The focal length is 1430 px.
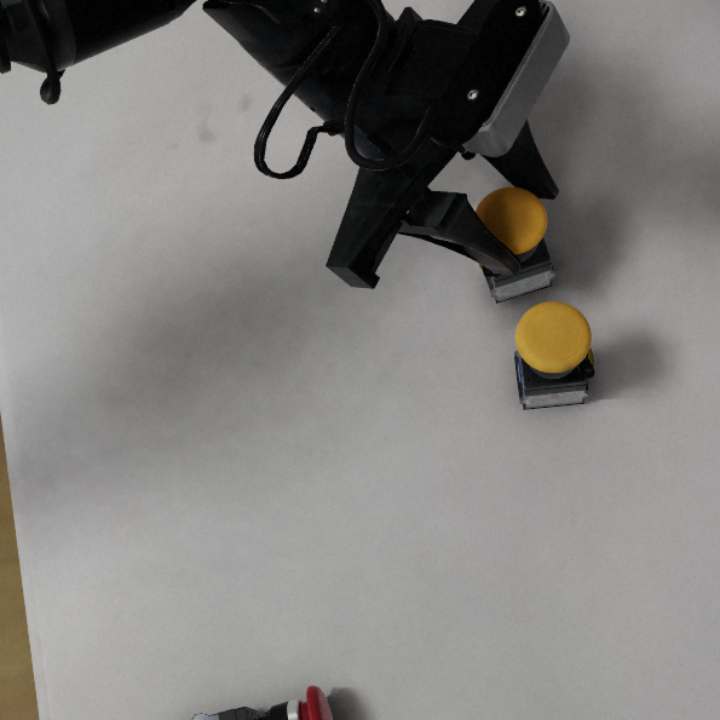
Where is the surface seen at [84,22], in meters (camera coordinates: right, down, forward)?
(-0.111, -0.135, 0.573)

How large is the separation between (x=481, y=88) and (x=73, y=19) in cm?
17.2

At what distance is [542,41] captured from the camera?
62.2cm

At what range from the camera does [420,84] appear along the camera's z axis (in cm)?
62.5

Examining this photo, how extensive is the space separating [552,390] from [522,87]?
7.62 inches

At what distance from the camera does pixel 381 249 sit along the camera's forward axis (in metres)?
0.689

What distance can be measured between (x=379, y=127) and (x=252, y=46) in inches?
2.66

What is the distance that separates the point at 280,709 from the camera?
71.6 centimetres

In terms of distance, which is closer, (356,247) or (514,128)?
(514,128)

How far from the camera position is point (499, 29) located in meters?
0.624

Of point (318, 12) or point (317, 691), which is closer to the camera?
point (318, 12)

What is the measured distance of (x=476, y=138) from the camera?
0.619 meters

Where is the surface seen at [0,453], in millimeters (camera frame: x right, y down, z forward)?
(-398, 103, 1585)

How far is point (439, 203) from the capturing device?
687 millimetres

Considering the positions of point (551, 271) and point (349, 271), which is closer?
point (349, 271)

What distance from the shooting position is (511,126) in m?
0.620

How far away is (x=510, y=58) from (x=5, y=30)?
0.689ft
